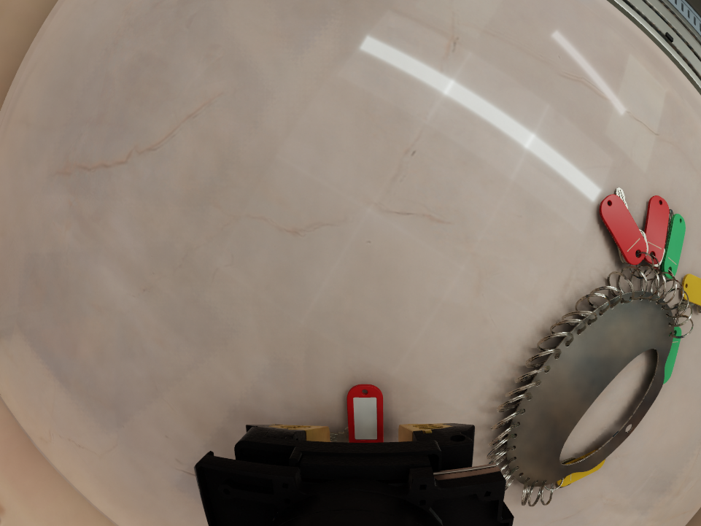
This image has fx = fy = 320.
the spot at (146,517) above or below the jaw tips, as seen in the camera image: below
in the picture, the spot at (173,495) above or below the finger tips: below
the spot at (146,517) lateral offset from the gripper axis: left: 9.2 inches
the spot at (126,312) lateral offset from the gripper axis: left: 6.7 inches
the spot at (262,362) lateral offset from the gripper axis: left: 2.4 inches
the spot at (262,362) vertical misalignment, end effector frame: up: 1.6 inches
